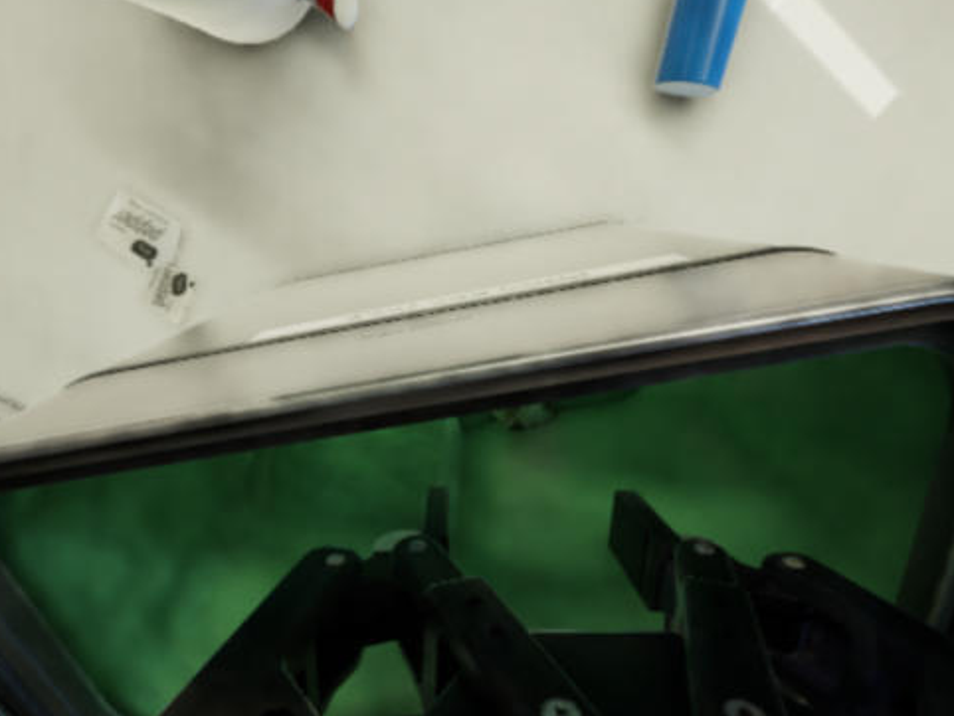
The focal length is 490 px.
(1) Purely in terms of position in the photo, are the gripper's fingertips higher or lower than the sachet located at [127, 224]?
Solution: lower
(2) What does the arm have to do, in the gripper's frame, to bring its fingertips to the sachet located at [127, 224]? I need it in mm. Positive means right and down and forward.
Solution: -199, -107, 143
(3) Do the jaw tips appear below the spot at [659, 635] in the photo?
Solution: no
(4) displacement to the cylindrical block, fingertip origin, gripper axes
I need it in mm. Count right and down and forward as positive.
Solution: 86, -175, 91
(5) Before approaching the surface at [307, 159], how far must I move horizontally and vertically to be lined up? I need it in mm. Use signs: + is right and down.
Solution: -97, -138
